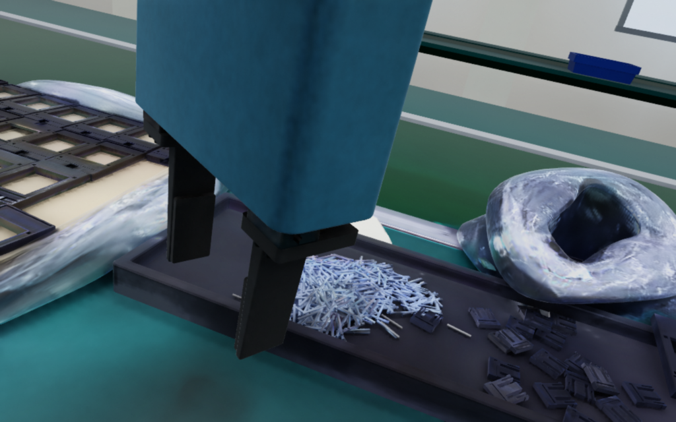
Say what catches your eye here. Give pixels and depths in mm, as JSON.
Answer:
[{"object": "dark latch", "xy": [564, 321], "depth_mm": 383}]

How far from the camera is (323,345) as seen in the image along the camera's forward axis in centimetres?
30.2

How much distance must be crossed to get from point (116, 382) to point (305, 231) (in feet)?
0.640

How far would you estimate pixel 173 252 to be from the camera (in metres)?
0.259

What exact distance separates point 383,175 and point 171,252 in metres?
0.147

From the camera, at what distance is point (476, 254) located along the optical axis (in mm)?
458

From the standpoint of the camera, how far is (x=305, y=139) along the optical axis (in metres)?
0.138

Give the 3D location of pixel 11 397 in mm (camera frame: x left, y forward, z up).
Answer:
(178, 256, -102)

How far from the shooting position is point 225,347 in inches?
12.47

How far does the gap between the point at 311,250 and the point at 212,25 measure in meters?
0.087

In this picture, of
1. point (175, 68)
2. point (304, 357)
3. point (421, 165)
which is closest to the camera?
point (175, 68)

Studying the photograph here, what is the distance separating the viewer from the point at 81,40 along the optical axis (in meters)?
1.172

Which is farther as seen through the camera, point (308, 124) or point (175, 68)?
point (175, 68)

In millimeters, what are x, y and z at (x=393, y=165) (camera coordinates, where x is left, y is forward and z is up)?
(-86, 731, 72)

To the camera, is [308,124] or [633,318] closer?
[308,124]

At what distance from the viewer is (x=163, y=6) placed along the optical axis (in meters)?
0.193

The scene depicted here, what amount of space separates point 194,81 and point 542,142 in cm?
97.9

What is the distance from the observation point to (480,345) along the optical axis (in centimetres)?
34.5
